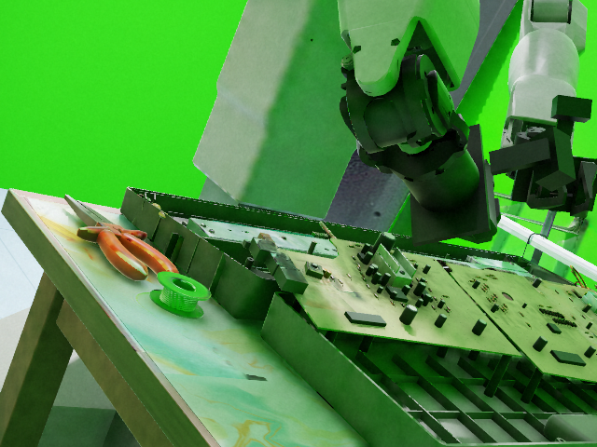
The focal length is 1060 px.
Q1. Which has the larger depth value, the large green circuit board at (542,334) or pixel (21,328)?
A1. pixel (21,328)

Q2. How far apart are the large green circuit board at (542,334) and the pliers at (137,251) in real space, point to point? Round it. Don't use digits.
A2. seventeen inches

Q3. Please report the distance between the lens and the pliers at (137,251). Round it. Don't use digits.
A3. thirty-nine inches

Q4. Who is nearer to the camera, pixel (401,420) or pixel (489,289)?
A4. pixel (401,420)

